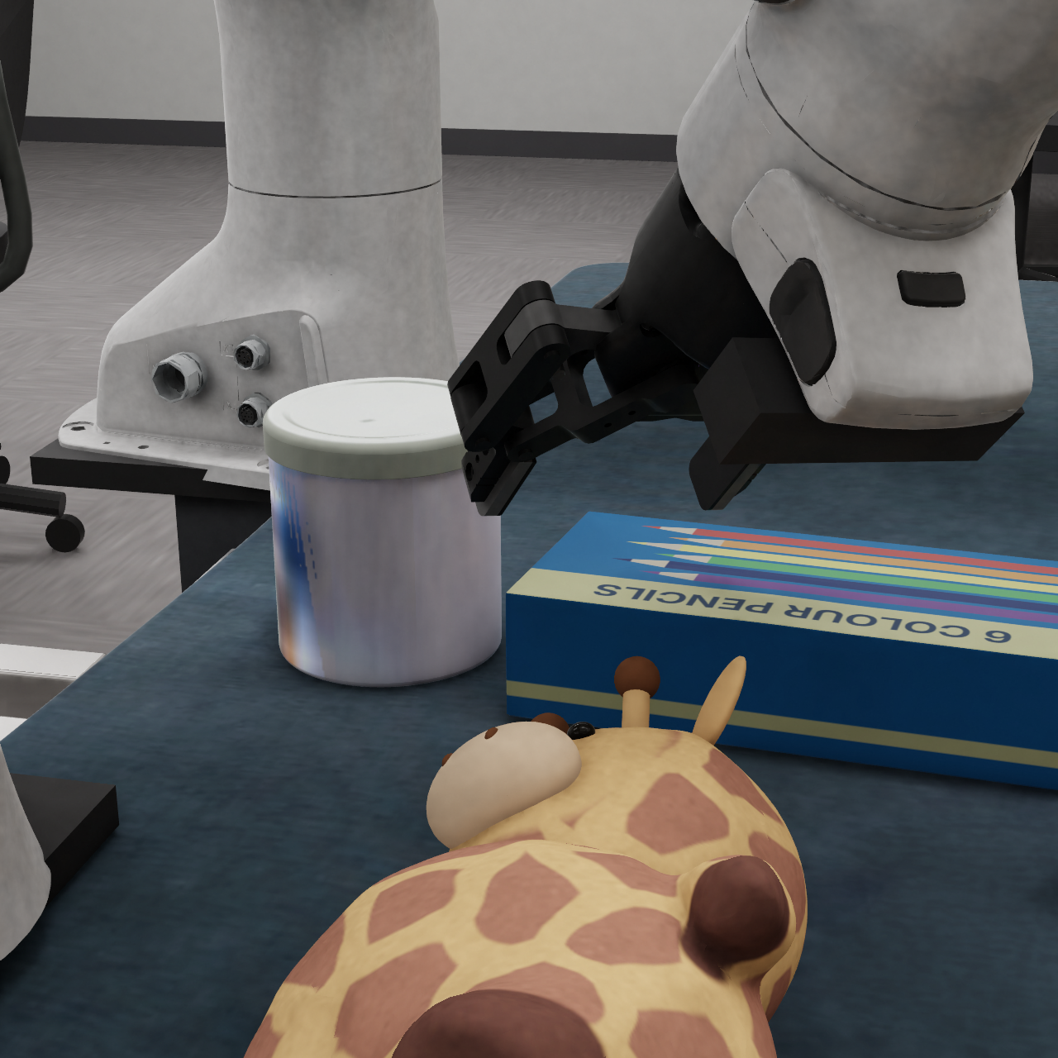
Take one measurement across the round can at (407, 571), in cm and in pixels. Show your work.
Physical size ≈ 9.0 cm
Opposite edges: (275, 571), (500, 571)
Apparent size = 500 - 275 = 225 px
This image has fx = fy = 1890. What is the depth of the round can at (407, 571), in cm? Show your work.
Distance from the camera = focal length · physical size / apparent size = 1890 · 9.0 / 225 = 75.6 cm
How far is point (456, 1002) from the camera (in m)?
0.339
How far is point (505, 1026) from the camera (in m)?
0.331
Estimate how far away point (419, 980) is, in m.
0.372
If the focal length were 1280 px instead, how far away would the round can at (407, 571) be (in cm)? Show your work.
Distance from the camera = focal length · physical size / apparent size = 1280 · 9.0 / 225 = 51.2 cm
